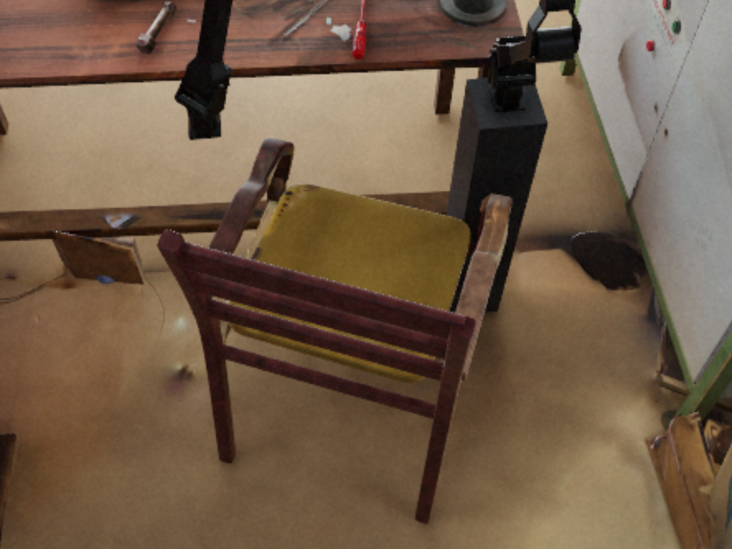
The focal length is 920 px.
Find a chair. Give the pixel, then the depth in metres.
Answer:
(322, 244), 2.024 metres

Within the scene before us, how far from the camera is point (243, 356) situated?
1.90 m

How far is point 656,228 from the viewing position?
231.4cm

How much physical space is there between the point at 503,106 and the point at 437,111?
1.02 metres

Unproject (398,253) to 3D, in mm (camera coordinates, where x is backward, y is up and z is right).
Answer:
(-2013, 48, 70)

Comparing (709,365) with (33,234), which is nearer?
(709,365)

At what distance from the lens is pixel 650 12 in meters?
2.22

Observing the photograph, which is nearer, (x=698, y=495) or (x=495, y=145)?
(x=495, y=145)

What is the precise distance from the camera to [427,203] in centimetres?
243.0

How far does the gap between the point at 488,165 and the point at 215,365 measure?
2.344 feet

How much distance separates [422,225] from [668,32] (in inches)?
28.81

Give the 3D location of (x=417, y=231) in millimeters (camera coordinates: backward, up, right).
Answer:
(-2041, 96, 114)

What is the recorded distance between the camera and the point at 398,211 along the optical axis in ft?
6.79

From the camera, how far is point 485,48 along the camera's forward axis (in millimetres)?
1972

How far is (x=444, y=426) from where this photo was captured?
6.080ft

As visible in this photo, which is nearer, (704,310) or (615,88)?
(704,310)

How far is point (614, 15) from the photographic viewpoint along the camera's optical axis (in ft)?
8.06

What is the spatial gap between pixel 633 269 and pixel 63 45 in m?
1.59
